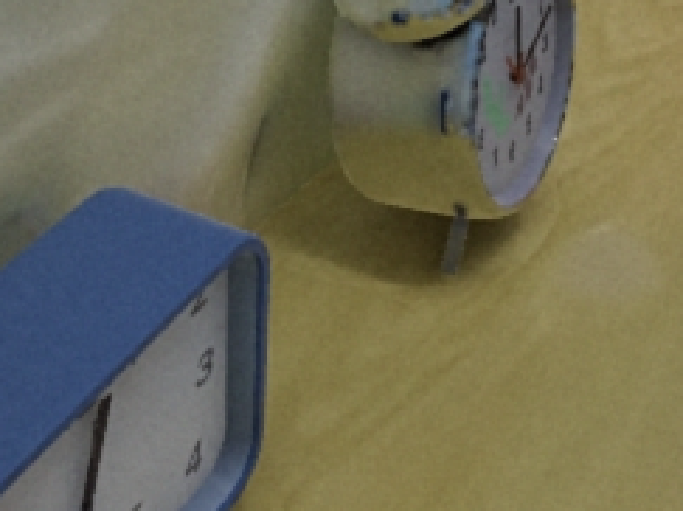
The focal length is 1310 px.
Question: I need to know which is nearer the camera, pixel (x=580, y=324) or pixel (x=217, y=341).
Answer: pixel (x=217, y=341)

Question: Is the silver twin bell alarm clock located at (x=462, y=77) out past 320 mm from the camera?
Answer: yes

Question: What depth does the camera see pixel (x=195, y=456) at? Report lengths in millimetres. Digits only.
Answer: 363

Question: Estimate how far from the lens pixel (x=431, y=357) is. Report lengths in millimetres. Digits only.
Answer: 447

